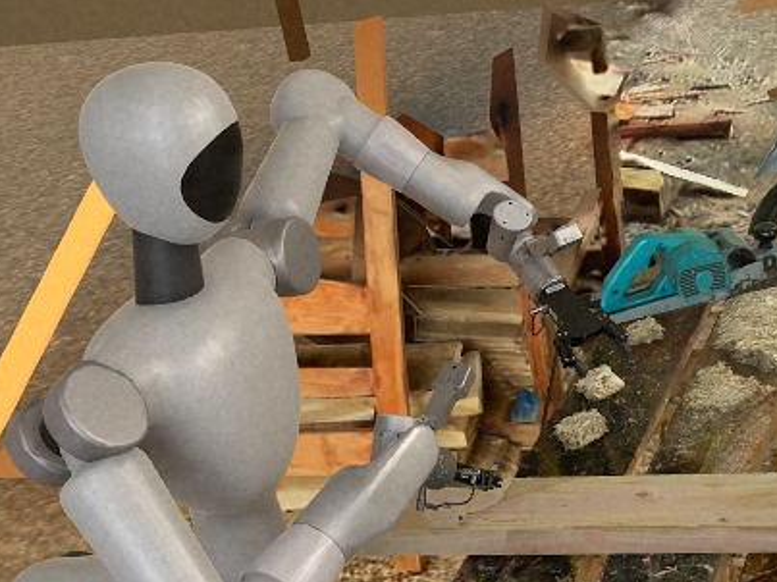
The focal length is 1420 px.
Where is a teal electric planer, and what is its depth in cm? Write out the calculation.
Pixel: (698, 259)
Edge pixels: (677, 227), (693, 304)
Span in the image = √((693 - 677)² + (304 - 227)²) = 79 px
True span ≈ 14.9 cm
Distance from the camera = focal length × true span / span in the image = 1420 × 14.9 / 79 = 267.8 cm
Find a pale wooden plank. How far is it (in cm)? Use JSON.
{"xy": [681, 521], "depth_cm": 192.1}
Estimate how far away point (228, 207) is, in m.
1.609
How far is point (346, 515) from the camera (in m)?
1.600
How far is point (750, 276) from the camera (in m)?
2.604
